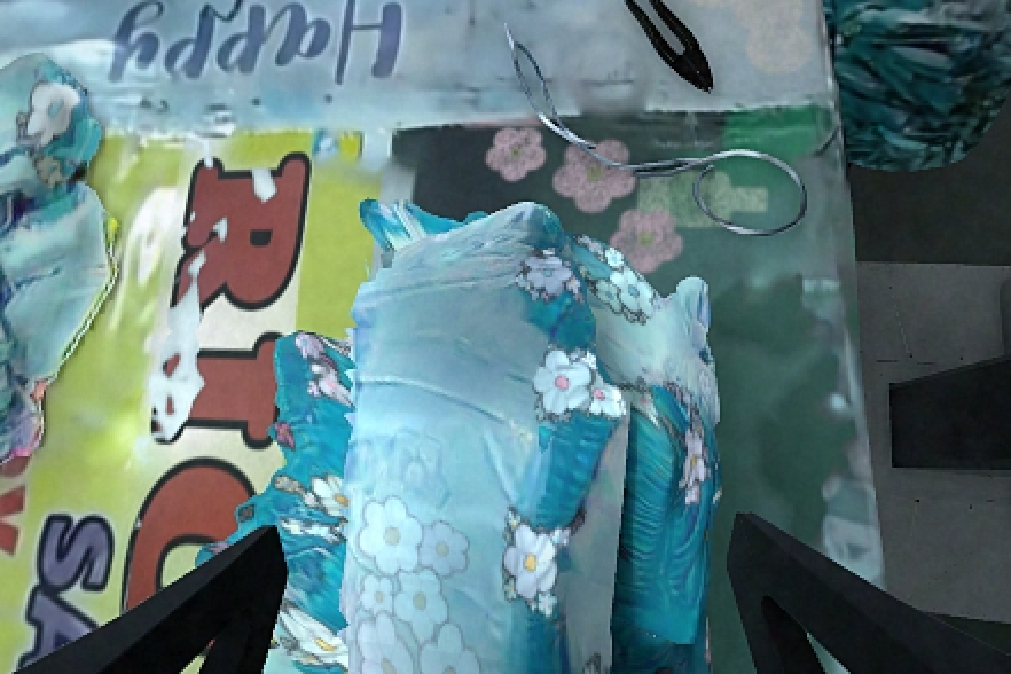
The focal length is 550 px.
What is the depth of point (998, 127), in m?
1.097
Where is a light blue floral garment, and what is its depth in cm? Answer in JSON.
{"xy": [459, 622], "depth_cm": 17.3}
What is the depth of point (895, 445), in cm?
78.1
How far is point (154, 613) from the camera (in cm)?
7.5
